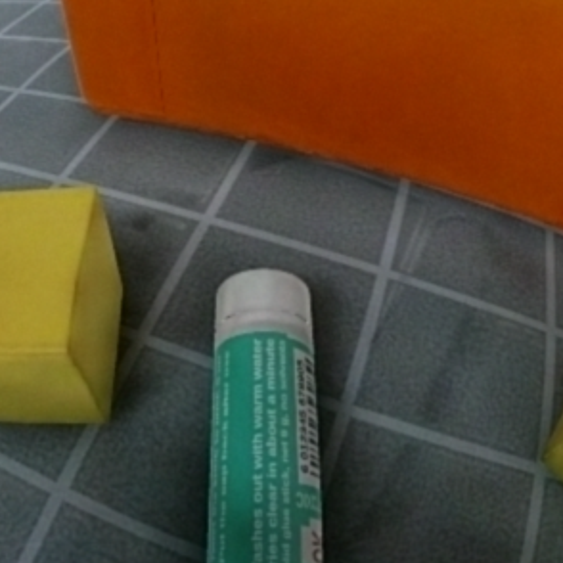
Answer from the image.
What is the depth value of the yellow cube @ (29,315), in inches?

about 3 inches

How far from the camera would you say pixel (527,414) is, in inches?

about 4 inches

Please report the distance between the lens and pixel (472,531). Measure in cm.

about 9 centimeters

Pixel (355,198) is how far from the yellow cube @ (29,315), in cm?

about 10 centimeters

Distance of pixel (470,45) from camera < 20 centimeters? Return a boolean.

true

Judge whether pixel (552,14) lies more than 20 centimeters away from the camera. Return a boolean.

false

